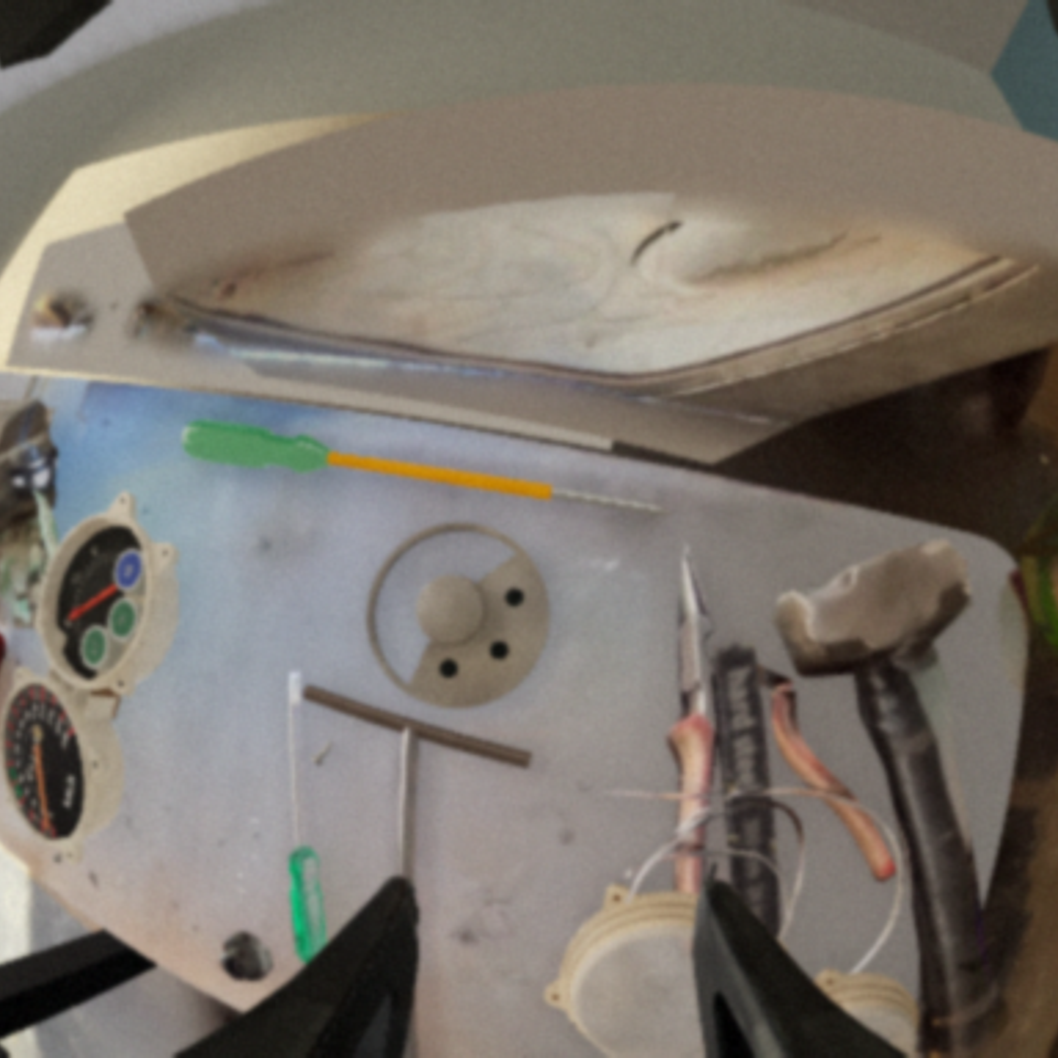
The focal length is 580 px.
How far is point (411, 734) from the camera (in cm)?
24.1
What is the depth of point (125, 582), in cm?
22.5
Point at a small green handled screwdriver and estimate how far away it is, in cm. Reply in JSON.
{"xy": [304, 932], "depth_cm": 20.1}
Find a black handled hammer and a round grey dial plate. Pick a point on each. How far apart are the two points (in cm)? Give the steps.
Black handled hammer: pixel (899, 602), depth ≈ 23.8 cm
Round grey dial plate: pixel (455, 621), depth ≈ 25.3 cm
Offset across the image ≈ 20.1 cm
Depth offset = 25.3 − 23.8 = 1.5 cm
Total distance = √(offset across the image² + depth offset²) = √(20.1² + 1.5²) = 20.2 cm
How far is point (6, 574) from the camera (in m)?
0.254
